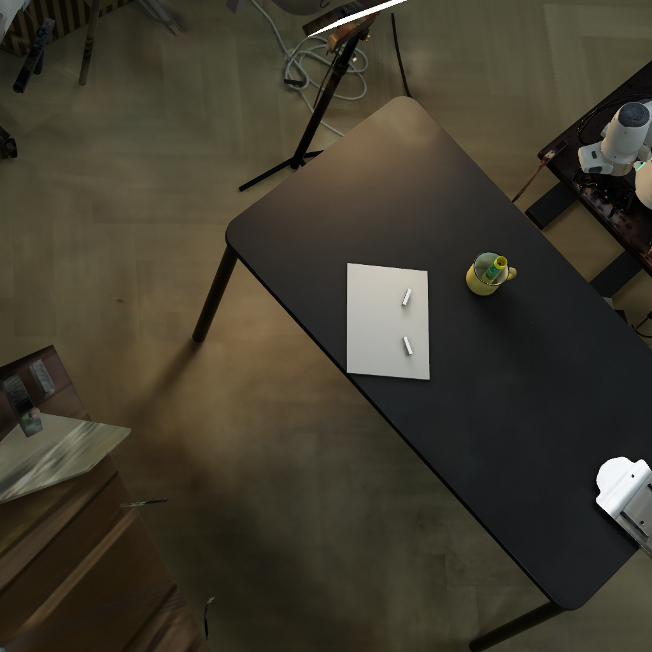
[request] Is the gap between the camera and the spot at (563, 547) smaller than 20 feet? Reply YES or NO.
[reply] YES
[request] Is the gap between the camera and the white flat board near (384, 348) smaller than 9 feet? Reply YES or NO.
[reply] NO
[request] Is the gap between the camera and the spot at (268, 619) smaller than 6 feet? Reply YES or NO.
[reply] NO
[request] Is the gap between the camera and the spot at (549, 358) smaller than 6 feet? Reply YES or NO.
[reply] NO
